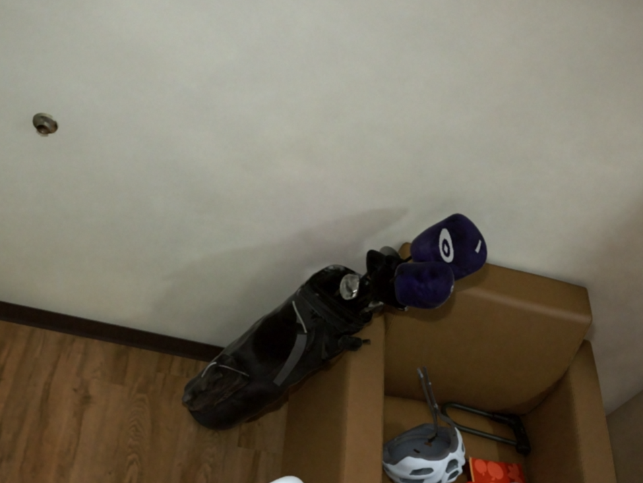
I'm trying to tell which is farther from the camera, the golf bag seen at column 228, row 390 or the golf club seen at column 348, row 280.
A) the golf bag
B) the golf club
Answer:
A
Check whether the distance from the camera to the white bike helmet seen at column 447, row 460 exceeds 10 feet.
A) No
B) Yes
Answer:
A
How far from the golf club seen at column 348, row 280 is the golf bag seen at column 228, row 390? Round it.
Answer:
2 feet
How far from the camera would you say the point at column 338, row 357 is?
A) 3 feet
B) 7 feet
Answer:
B
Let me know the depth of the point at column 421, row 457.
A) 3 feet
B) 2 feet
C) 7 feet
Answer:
C
